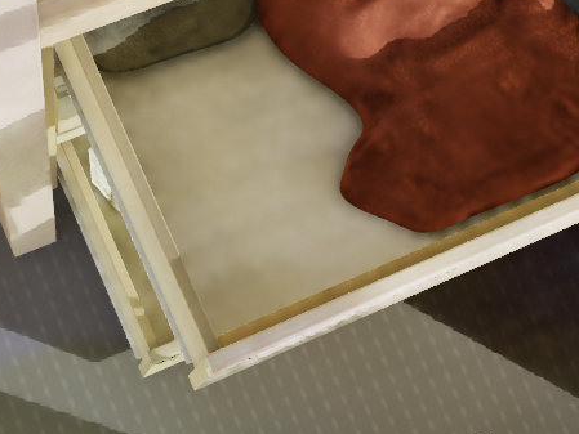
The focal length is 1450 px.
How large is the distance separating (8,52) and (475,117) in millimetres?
543

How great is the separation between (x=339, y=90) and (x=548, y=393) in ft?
2.493

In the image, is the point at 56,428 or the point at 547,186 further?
the point at 56,428

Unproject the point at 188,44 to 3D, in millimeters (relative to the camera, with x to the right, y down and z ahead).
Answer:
(-105, -181, 1512)

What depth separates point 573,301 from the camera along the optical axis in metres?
2.133

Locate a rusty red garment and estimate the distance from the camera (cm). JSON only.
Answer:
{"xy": [533, 112], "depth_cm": 155.4}

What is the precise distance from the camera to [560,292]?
2.133m

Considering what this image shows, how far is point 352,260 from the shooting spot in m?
1.519

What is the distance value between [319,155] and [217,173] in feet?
0.363

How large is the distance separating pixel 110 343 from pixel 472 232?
0.775m

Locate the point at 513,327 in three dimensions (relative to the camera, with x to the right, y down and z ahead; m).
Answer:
(0.325, 0.161, 2.112)

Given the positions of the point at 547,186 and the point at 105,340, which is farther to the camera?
the point at 105,340

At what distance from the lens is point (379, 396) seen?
2065mm

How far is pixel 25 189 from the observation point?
1.674m

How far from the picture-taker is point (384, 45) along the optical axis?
1.478 meters

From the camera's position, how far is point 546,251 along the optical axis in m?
2.143

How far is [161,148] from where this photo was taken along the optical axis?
4.963ft

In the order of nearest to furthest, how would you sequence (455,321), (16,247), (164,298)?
1. (164,298)
2. (16,247)
3. (455,321)
